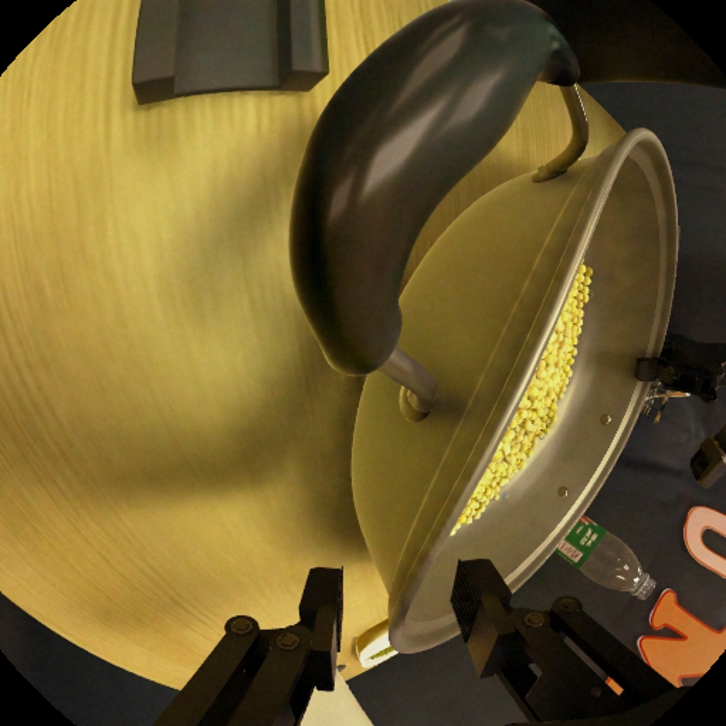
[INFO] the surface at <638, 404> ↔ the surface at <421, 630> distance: 24.6 cm.
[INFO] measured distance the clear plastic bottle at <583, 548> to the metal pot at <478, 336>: 41.4 cm.
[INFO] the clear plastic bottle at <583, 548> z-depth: 28.5 cm.
